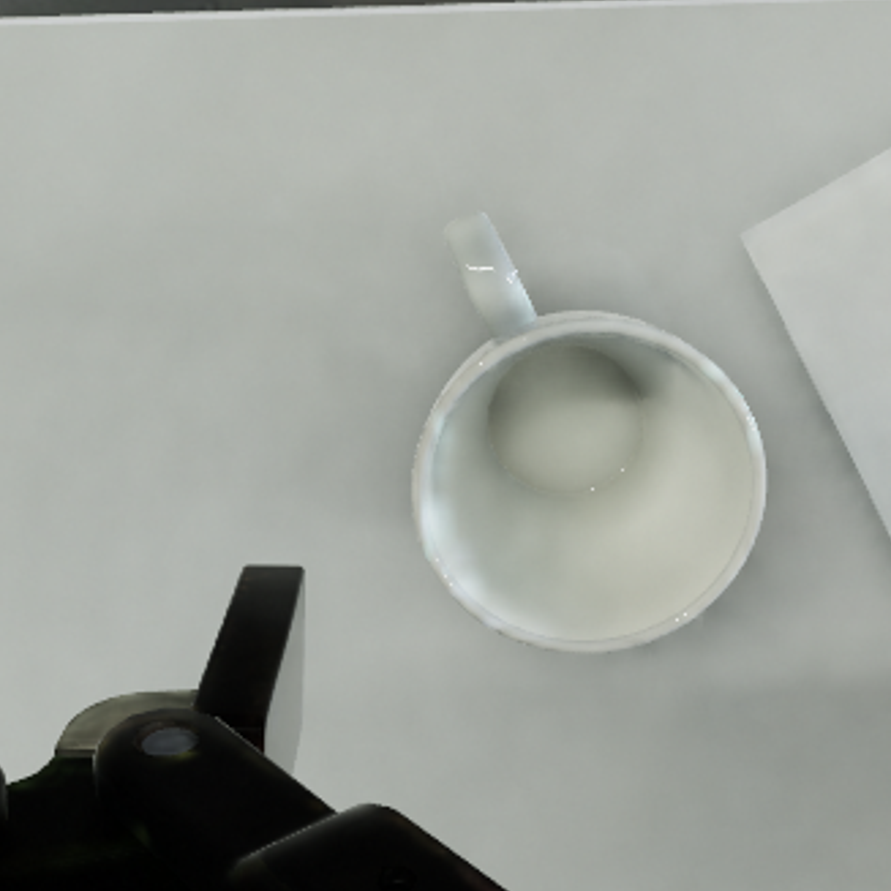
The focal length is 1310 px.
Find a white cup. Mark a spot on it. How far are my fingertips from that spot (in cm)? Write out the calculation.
Where the fingertips would meet: pixel (639, 604), depth ≈ 17.0 cm
White cup: pixel (603, 475), depth ≈ 27.7 cm
Ahead = object depth - fingertip depth = 27.7 - 17.0 = 10.7 cm
Right of the fingertips ≈ 0.8 cm
Down from the fingertips ≈ -1.0 cm
Straight-line distance = √(ahead² + right² + down²) = √(10.7² + 0.8² + (-1.0)²) = 10.8 cm
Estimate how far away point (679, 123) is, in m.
0.26
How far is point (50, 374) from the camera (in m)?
0.28
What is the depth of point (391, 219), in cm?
26.7
